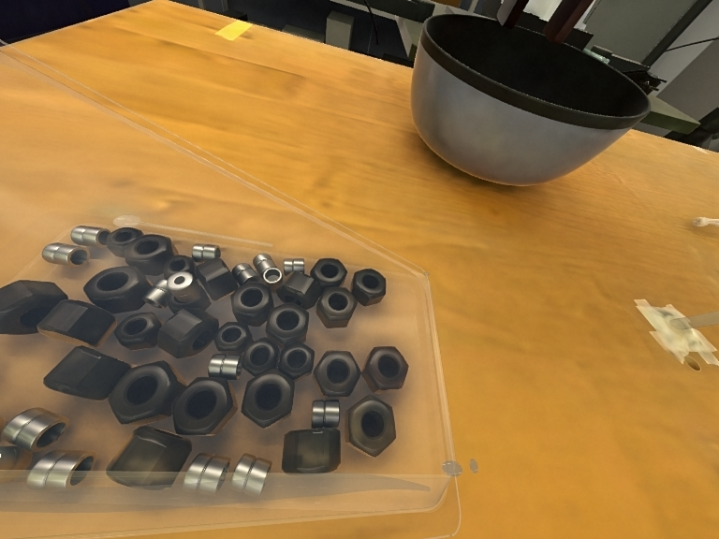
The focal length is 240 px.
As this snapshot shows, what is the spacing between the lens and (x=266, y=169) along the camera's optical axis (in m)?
0.18

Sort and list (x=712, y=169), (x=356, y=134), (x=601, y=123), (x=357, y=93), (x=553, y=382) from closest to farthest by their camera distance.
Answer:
(x=553, y=382)
(x=601, y=123)
(x=356, y=134)
(x=357, y=93)
(x=712, y=169)

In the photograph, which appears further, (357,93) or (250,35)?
(250,35)

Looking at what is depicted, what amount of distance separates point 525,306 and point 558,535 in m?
0.10

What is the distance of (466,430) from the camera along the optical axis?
105 mm

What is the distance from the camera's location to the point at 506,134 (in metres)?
0.16

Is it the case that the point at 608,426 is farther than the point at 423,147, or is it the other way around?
the point at 423,147

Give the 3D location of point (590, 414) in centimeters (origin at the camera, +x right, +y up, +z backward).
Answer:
(11.3, -7.1, -12.0)

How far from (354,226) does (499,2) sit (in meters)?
0.72

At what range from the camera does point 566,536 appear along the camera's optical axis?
91 millimetres

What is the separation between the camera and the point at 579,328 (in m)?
0.15

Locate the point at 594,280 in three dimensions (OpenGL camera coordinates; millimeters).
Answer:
(174, -8, -181)

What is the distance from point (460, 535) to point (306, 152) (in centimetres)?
23.5

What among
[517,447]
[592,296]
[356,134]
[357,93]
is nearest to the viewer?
[517,447]

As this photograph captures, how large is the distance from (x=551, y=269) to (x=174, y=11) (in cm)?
53.6

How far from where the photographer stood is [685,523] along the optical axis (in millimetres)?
101

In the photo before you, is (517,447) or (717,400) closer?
(517,447)

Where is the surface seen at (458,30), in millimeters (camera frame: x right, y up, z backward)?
(94, 228, -233)

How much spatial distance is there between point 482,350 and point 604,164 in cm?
36.8

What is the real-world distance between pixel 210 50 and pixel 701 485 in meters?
0.50

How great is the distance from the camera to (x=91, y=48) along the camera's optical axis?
0.744 ft

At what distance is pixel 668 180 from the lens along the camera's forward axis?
33.5 cm

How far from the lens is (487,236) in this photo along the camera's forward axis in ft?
0.61
